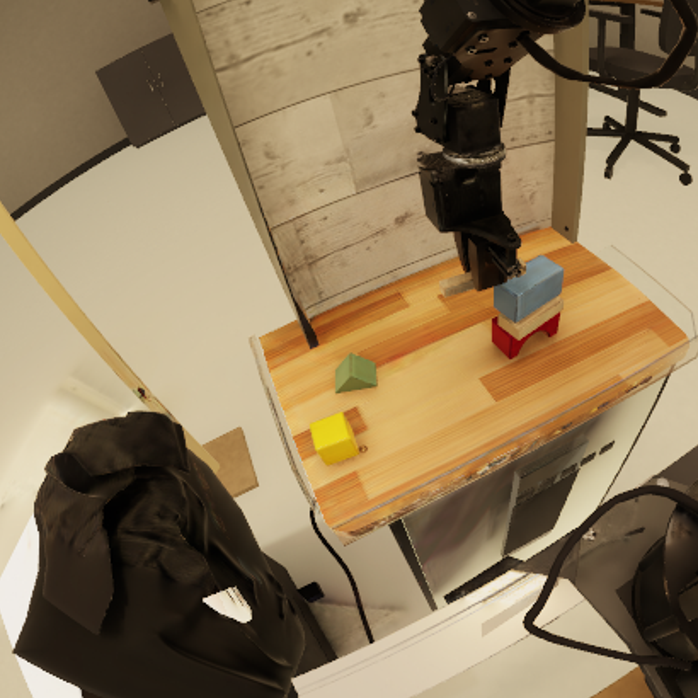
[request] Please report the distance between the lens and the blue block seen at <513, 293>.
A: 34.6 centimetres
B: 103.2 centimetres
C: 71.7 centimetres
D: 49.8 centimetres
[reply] A
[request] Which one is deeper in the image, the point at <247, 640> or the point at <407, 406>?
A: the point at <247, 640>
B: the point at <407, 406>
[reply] B
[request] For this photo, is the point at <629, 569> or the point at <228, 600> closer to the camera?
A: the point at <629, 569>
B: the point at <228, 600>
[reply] A
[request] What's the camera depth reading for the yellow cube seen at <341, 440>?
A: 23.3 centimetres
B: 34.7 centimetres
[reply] B
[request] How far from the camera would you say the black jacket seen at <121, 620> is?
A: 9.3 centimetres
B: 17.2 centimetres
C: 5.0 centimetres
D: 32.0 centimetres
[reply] D
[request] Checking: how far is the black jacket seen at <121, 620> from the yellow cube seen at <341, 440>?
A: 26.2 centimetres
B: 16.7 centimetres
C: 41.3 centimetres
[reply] A
